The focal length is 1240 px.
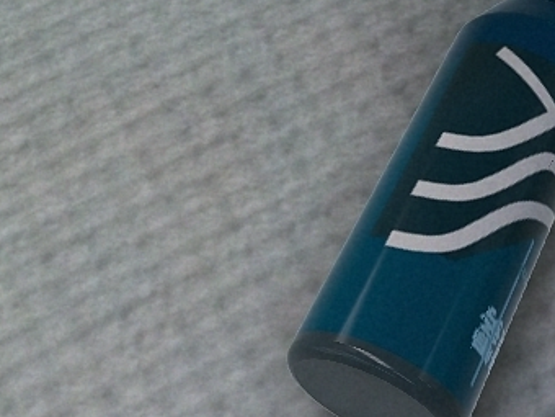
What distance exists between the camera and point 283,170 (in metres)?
0.33

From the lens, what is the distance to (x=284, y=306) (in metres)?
0.31

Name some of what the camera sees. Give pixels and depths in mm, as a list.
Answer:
- blue bottle (454, 264): 265 mm

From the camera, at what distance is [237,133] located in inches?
13.03

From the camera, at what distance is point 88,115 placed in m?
0.34

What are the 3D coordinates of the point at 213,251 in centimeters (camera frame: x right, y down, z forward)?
(-1.6, 1.1, 31.4)

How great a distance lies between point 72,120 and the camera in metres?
0.33

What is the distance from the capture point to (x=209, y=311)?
30.6 centimetres

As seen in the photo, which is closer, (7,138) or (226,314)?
(226,314)

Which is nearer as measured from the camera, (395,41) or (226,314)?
(226,314)

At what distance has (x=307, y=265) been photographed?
0.31 metres

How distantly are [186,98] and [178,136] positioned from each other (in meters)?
0.01

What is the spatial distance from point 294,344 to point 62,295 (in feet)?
0.23

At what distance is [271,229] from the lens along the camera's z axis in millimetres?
317

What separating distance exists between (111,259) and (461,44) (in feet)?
0.33

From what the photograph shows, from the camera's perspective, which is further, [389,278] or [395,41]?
[395,41]

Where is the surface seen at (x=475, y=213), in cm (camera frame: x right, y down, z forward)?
(4.3, 0.1, 27.1)

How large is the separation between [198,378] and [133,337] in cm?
1.9
